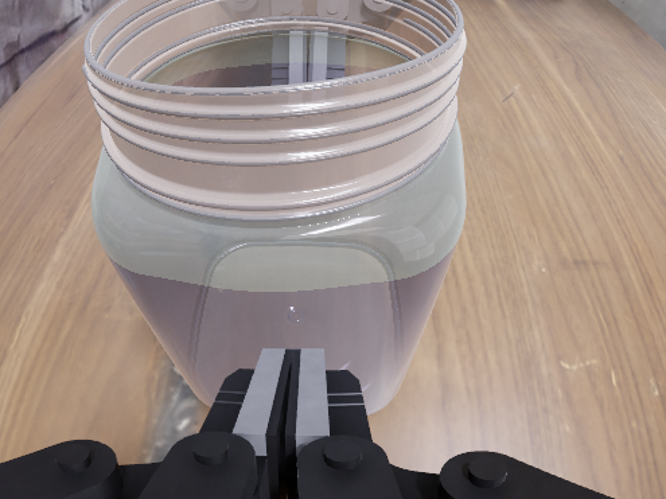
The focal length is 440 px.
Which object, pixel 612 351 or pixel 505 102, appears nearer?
pixel 612 351

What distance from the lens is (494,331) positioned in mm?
189

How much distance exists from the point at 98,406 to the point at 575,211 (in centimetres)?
26.8

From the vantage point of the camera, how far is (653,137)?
28.5cm

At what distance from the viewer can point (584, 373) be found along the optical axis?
0.567 feet

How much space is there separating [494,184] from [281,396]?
213 millimetres

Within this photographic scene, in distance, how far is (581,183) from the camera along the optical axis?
0.250m

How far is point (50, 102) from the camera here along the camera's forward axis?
327mm

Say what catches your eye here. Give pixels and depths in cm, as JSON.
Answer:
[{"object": "clear plastic jar", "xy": [322, 178], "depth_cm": 7.0}]

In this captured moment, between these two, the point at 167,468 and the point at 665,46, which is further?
the point at 665,46

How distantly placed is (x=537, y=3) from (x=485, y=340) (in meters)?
0.489

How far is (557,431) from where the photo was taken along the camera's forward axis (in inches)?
6.20

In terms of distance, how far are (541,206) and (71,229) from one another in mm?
275

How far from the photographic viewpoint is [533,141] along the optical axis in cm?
27.5

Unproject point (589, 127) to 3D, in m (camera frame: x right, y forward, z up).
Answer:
(0.196, 0.289, 0.091)

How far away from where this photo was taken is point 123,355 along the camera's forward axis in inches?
7.16

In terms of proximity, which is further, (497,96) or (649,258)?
(497,96)

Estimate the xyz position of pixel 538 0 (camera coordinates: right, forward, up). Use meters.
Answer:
(0.272, 0.472, 0.320)
